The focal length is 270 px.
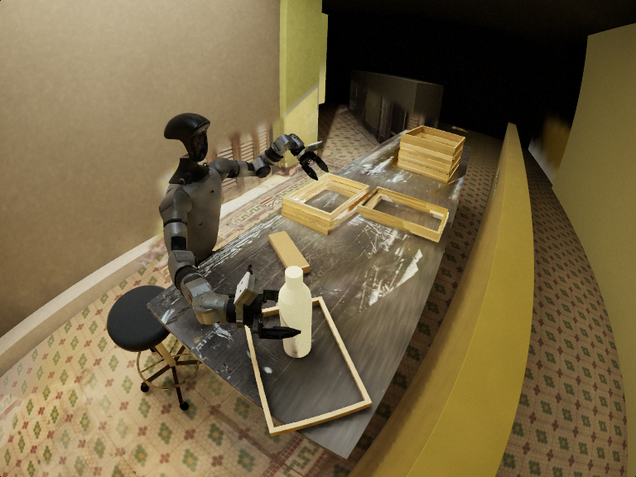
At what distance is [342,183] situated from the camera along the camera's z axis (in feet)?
3.92

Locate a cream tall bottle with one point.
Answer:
(295, 307)

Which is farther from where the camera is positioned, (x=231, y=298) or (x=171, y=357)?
(x=171, y=357)

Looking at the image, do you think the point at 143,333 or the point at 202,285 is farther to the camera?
the point at 143,333

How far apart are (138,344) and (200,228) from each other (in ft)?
1.74

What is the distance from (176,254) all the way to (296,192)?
591 millimetres

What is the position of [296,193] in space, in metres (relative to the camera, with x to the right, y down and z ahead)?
(-0.087, -0.179, 1.075)

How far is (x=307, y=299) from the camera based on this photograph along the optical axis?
477 millimetres

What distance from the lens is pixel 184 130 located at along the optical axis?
65.2 centimetres

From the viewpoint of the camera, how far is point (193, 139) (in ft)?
2.23

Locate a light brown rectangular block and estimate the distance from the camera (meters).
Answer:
(281, 247), 0.854 meters

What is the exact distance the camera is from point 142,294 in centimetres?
100.2

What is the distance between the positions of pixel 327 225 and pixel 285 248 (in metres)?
0.19

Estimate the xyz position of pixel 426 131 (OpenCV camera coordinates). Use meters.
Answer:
(0.754, -0.742, 1.693)

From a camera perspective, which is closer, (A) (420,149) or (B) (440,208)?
(B) (440,208)

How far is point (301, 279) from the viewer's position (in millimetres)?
455

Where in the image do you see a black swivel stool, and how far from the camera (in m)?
(127, 311), 0.915 m

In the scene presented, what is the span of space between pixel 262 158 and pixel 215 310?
70.7cm

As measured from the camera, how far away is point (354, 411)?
1.548 feet

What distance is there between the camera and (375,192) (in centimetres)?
110.9
